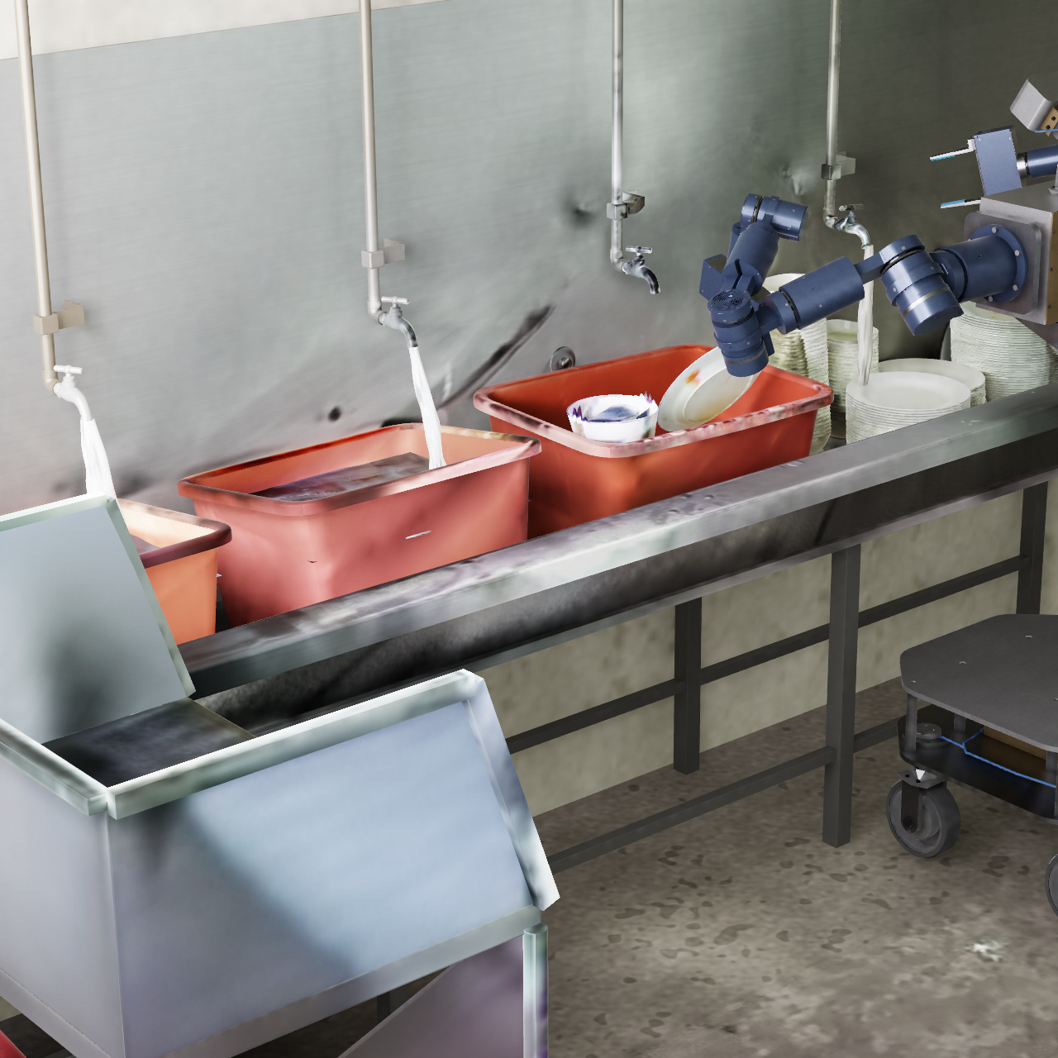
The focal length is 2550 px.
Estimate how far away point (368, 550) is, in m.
4.178
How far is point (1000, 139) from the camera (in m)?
5.004
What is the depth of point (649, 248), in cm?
477.9
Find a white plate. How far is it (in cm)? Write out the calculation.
Pixel: (947, 395)
Edges: (846, 390), (970, 390)
Apparent span = 970 - 846 = 124 px
Actual span ≈ 25.0 cm
Depth = focal length × actual span / apparent span = 2550 × 25.0 / 124 = 514.1 cm
